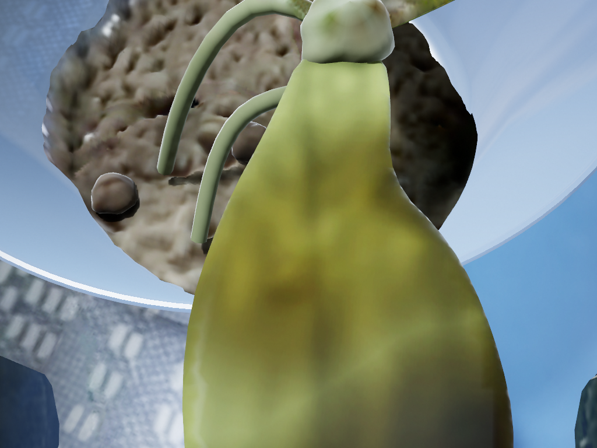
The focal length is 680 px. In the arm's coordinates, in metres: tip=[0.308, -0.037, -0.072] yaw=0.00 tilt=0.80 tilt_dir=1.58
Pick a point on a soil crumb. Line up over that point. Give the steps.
Soil crumb: at (108, 190)
Going straight down, the gripper lands at: (309, 375)
Gap right in the image ~ -0.057 m
Gap up in the image ~ 0.064 m
Image right, in the arm's axes = (cos(yaw), sin(yaw)) = (cos(0.00), sin(0.00)) = (1.000, 0.000)
Image up, in the arm's axes = (-sin(yaw), cos(yaw)) = (0.000, 1.000)
Move = gap right * image right + gap up * image up = -0.057 * (1.000, 0.000) + 0.064 * (0.000, 1.000) = (-0.057, 0.064) m
New position = tip + move = (0.308, -0.037) + (-0.057, 0.064) = (0.251, 0.027) m
Distance to move = sqrt((-0.057)**2 + 0.064**2) = 0.086 m
Lined up before the move (within 0.02 m)? 0.086 >= 0.02, so no
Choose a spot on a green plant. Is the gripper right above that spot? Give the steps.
Green plant: at (344, 339)
Going straight down, the gripper lands at: (309, 375)
Gap right in the image ~ 0.005 m
Gap up in the image ~ 0.005 m
Image right, in the arm's axes = (cos(yaw), sin(yaw)) = (cos(0.00), sin(0.00)) = (1.000, 0.000)
Image up, in the arm's axes = (-sin(yaw), cos(yaw)) = (0.000, 1.000)
Move = gap right * image right + gap up * image up = 0.005 * (1.000, 0.000) + 0.005 * (0.000, 1.000) = (0.005, 0.005) m
New position = tip + move = (0.308, -0.037) + (0.005, 0.005) = (0.313, -0.032) m
Distance to move = sqrt(0.005**2 + 0.005**2) = 0.007 m
Lined up (within 0.02 m)? 0.007 < 0.02, so yes
